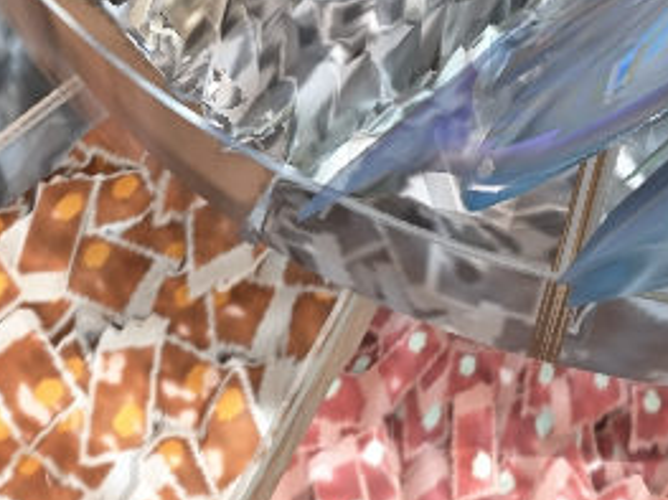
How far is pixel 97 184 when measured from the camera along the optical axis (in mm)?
764

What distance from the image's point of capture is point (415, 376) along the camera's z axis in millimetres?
709

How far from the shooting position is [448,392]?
2.307 ft

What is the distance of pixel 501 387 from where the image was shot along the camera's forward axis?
70.5cm

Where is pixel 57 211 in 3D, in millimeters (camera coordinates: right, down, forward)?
(-131, -18, 764)

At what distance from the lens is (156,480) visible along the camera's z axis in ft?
2.331

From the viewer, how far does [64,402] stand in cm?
73.5

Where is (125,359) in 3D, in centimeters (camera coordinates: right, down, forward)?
(-9.4, 4.9, 72.9)

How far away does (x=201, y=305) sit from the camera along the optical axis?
73.5 cm

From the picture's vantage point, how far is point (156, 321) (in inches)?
28.84

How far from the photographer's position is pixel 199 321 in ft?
2.410

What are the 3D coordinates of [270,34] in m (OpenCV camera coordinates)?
(-0.025, -0.086, 0.651)
